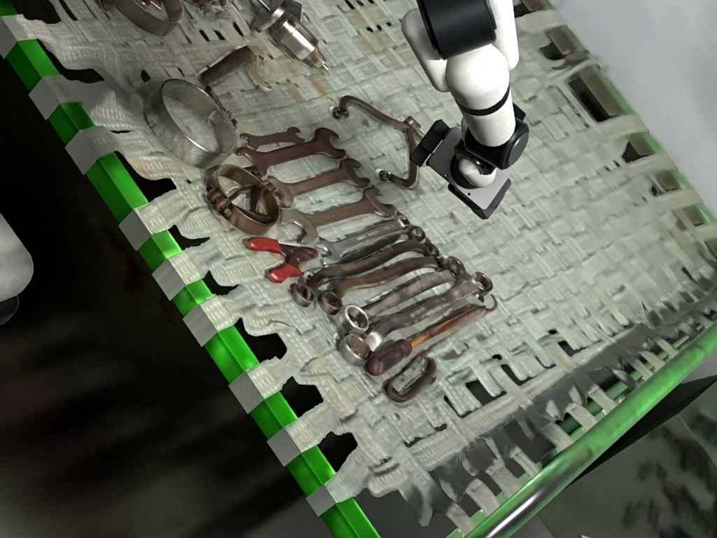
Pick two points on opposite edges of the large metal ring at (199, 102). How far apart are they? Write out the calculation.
Real size ~ 12.8 cm
Opposite edges: (160, 85), (226, 159)
Apparent size = sqrt((226 - 160)**2 + (159 - 85)**2) = 99 px
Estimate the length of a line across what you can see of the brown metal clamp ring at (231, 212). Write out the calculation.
Real size ~ 10.4 cm
Opposite edges: (216, 169), (273, 226)
Apparent size = sqrt((273 - 216)**2 + (226 - 169)**2) = 81 px
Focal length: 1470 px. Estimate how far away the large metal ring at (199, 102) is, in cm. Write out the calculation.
Distance from the camera = focal length * real size / apparent size = 1470 * 12.8 / 99 = 190.1 cm
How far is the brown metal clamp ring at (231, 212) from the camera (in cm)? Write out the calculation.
Distance from the camera = focal length * real size / apparent size = 1470 * 10.4 / 81 = 188.7 cm
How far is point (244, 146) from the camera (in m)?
2.037
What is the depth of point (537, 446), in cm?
295.4
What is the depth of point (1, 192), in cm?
240.2
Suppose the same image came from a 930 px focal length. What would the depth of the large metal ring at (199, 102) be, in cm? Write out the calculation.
Distance from the camera = focal length * real size / apparent size = 930 * 12.8 / 99 = 120.2 cm
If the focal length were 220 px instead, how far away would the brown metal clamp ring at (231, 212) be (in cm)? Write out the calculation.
Distance from the camera = focal length * real size / apparent size = 220 * 10.4 / 81 = 28.2 cm
